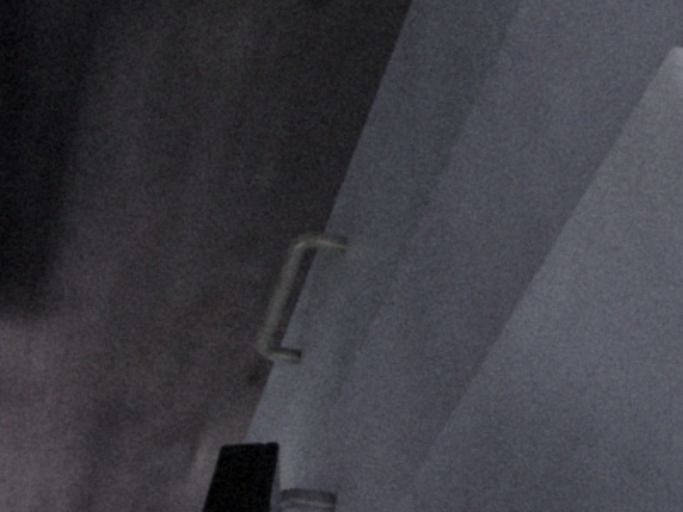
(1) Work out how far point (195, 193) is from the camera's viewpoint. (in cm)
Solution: Approximately 84.7 centimetres.
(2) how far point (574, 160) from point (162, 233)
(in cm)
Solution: Approximately 59.2 centimetres.
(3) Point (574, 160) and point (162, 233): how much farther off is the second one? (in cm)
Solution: Approximately 56.3 centimetres.
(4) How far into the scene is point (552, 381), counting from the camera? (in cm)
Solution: Approximately 26.5 centimetres.
